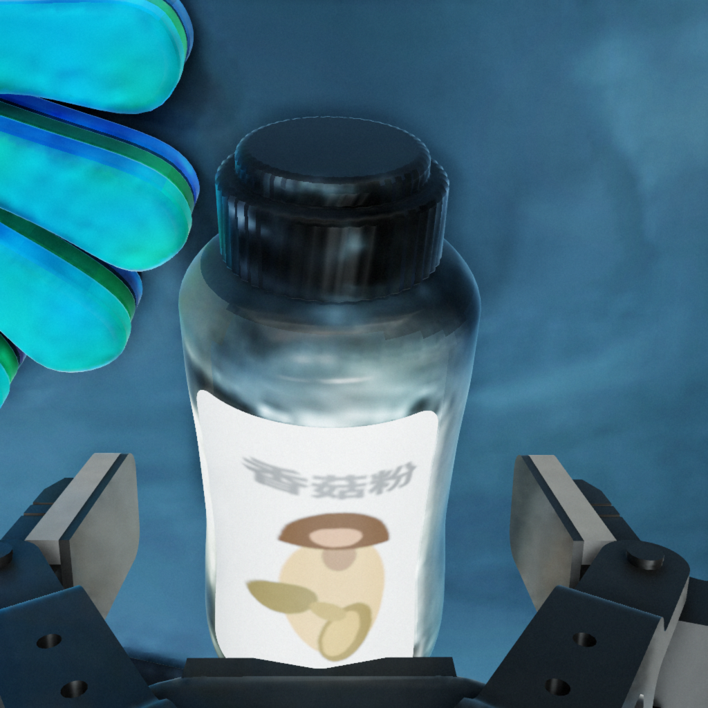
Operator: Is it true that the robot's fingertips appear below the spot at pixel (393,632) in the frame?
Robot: no
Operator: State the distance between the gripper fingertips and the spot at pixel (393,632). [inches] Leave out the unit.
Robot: 1.6
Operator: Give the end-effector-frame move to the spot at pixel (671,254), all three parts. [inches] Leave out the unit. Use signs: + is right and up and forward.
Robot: [3.2, 1.7, 1.5]
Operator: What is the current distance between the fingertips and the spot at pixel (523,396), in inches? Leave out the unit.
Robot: 2.9
